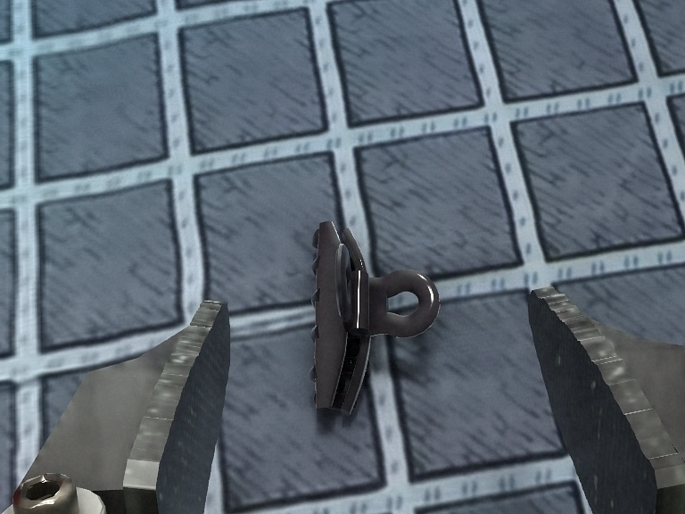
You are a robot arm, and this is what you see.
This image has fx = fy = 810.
<question>camera to point (78, 390) distance pls
(in centimeters)</question>
<answer>9.9</answer>
<question>In this picture, how far from the camera is point (200, 385)? (in centimeters)</question>
<answer>10.5</answer>
<question>Tell me how far into the scene point (633, 494) sits, measured from the camera. (in centimeters)</question>
<answer>8.6</answer>
<question>Pick the nearer of point (663, 381) and point (367, 332).</question>
<answer>point (663, 381)</answer>
<question>how far point (367, 332) from point (78, 390)
(in centimeters)</question>
<answer>7.6</answer>
<question>Distance, point (355, 385) to point (200, 385)? (in centimeters)</question>
<answer>6.6</answer>
